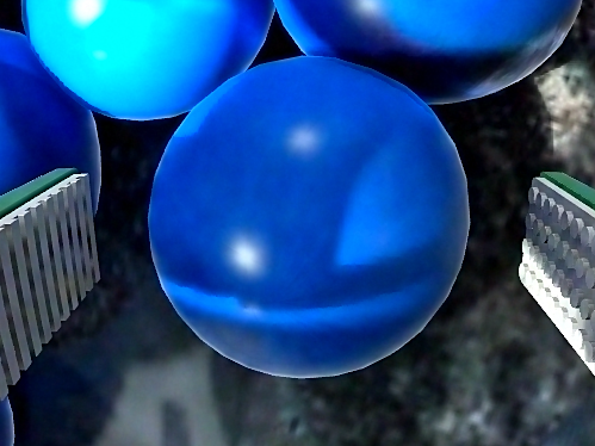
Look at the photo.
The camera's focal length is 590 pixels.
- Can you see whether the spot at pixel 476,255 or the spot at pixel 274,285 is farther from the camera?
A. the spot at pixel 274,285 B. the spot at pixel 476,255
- B. the spot at pixel 476,255
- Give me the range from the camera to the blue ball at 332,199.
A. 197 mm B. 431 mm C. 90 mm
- C. 90 mm
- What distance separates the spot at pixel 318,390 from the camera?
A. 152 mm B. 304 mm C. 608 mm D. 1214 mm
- A. 152 mm
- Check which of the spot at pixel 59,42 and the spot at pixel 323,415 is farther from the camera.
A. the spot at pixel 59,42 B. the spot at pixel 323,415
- B. the spot at pixel 323,415
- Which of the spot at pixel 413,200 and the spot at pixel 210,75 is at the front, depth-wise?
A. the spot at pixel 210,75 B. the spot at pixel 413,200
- B. the spot at pixel 413,200
